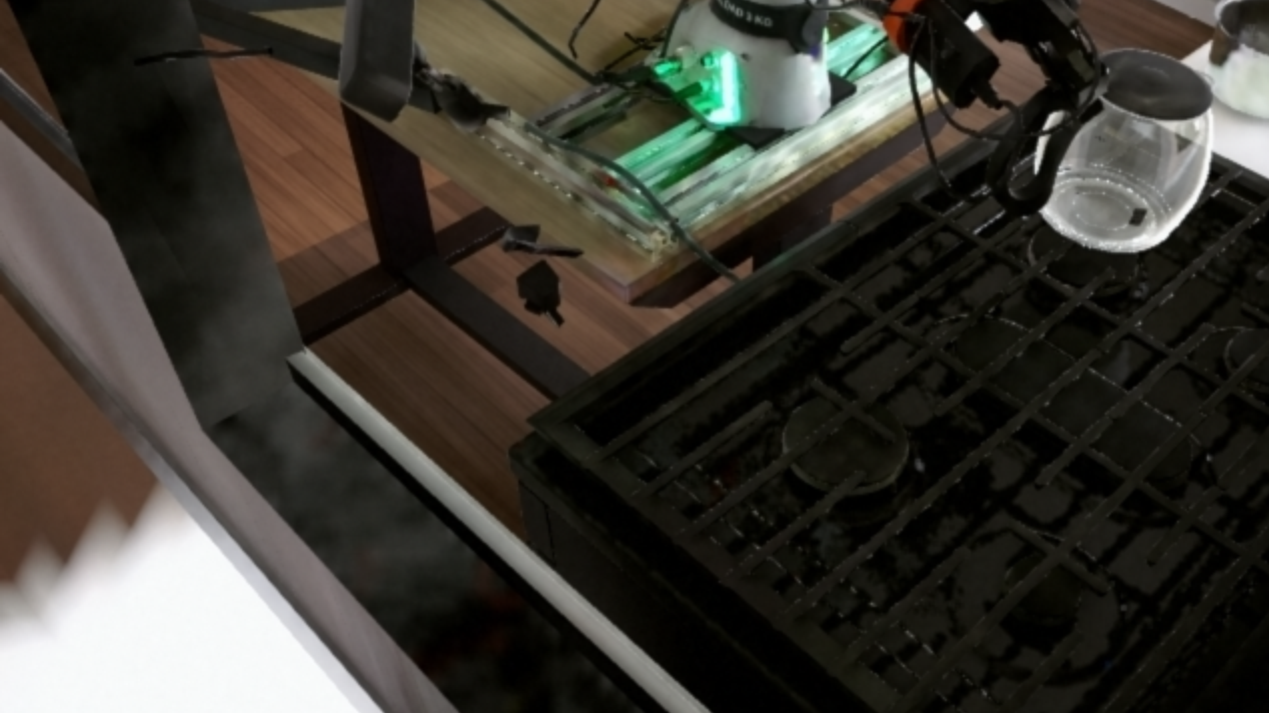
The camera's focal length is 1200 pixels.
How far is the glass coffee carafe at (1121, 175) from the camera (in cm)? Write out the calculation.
Real size ≈ 14.6 cm
Endpoints: (1035, 166), (1202, 184)
Apparent size = √((1202 − 1035)² + (184 − 166)²) = 168 px
Depth = focal length × real size / apparent size = 1200 × 14.6 / 168 = 104.3 cm
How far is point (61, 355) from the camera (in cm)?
217.9
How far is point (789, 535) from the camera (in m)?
0.89
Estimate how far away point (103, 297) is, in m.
1.60
